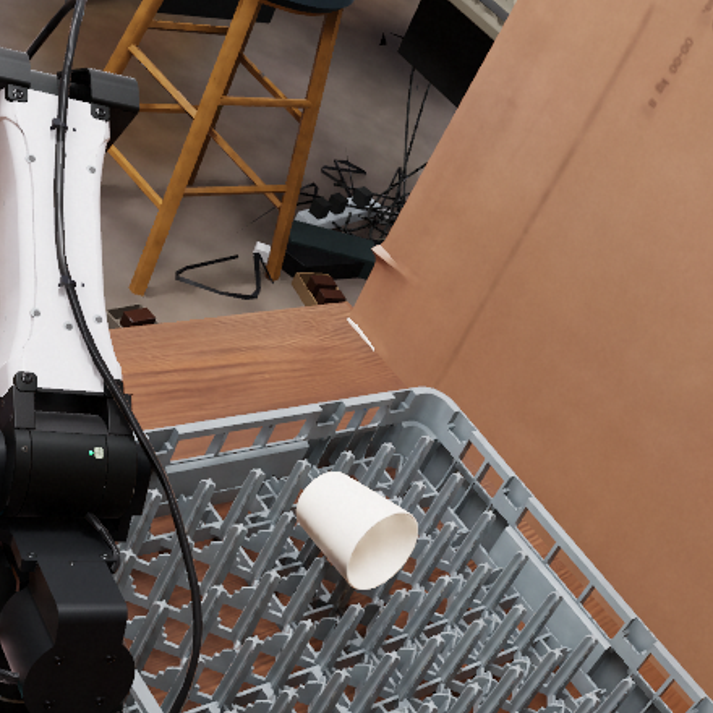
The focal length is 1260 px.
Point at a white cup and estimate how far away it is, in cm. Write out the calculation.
Position in the image: (333, 503)
Opposite edges: (318, 476), (398, 570)
Size in the image = √((398 − 318)² + (570 − 476)²) = 123 px
Actual size ≈ 10.5 cm
Depth = focal length × actual size ÷ size in the image = 1260 × 10.5 ÷ 123 = 107.6 cm
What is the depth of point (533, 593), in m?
1.240
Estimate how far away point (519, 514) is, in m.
1.247
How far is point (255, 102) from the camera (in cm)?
254.1
